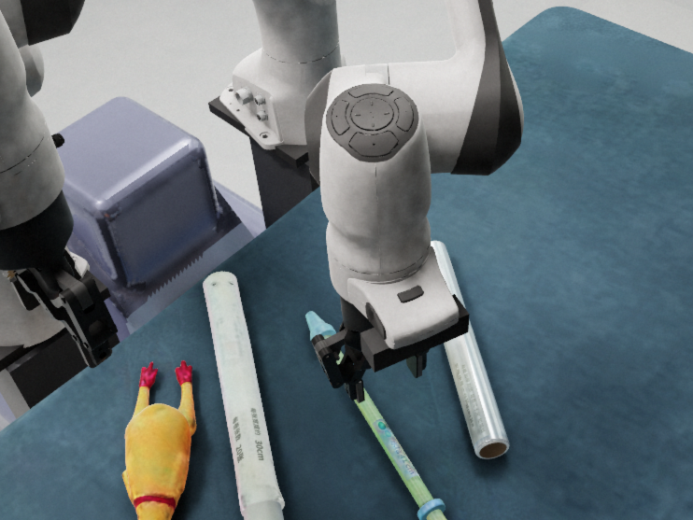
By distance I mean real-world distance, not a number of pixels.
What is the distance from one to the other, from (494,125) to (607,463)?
0.447 meters

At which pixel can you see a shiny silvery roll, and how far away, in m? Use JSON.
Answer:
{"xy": [481, 411], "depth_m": 0.996}

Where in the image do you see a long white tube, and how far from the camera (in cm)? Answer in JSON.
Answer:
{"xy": [250, 469], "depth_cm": 96.7}

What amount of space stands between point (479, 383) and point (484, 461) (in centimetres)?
8.7

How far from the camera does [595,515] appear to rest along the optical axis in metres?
0.944

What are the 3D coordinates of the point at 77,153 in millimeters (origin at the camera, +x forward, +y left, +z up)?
(1345, 393, 156)

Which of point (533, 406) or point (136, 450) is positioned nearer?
point (136, 450)

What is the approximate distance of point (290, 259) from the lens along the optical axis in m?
1.218

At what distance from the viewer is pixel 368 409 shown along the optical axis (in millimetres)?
1023

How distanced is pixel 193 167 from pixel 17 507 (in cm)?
55.6

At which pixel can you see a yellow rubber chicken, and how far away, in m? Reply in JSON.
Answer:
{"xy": [171, 427], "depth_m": 0.983}

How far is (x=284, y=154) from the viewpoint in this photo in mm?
1347

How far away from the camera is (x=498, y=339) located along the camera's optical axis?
1.107 m

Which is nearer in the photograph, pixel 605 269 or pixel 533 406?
pixel 533 406

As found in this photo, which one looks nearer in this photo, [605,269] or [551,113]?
[605,269]

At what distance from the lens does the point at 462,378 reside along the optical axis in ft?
3.385

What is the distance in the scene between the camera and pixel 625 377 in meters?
1.057

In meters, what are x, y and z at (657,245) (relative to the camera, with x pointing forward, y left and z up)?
(1.193, -0.413, 0.019)

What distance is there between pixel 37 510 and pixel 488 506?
48.3 cm

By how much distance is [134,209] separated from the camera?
130.4 cm
